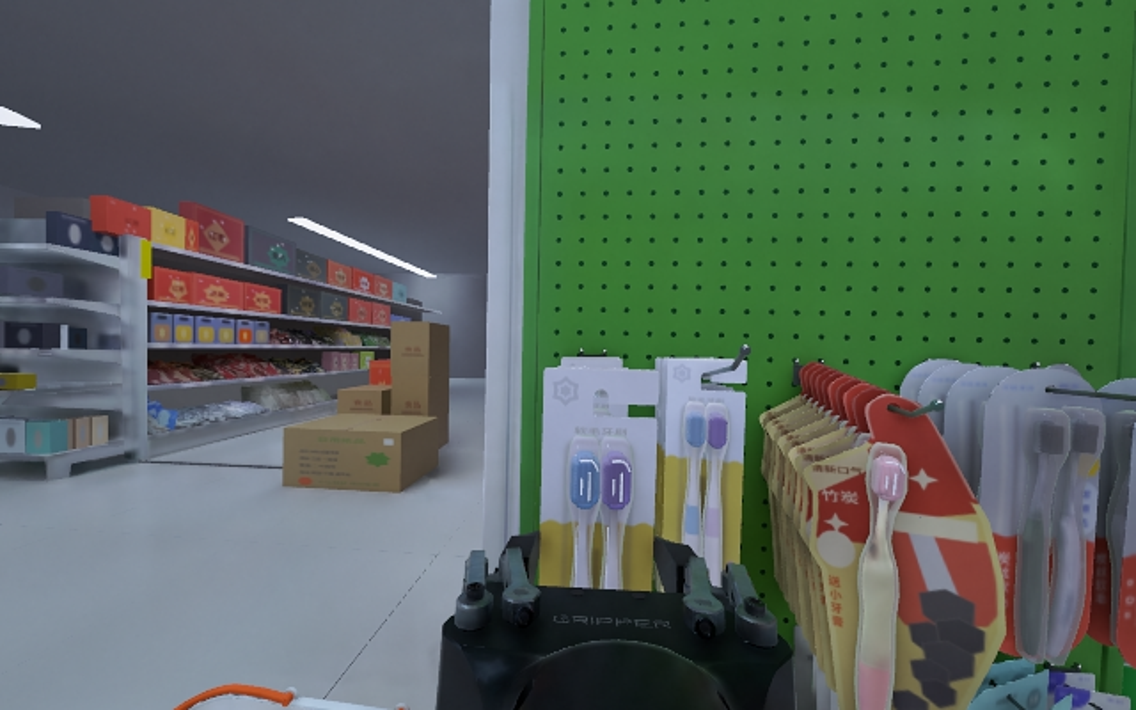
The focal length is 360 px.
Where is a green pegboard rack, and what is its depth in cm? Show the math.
Pixel: (891, 173)
Edge pixels: (538, 325), (1117, 336)
Size in the image = sqrt((1117 - 538)^2 + (336 - 325)^2) = 579 px
True size: about 57.3 cm
Depth = focal length * true size / size in the image = 360 * 57.3 / 579 = 35.6 cm
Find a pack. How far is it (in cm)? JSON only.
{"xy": [840, 391], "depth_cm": 29.2}
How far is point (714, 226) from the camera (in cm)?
38.1
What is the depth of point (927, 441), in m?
0.23
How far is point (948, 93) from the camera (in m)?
0.36
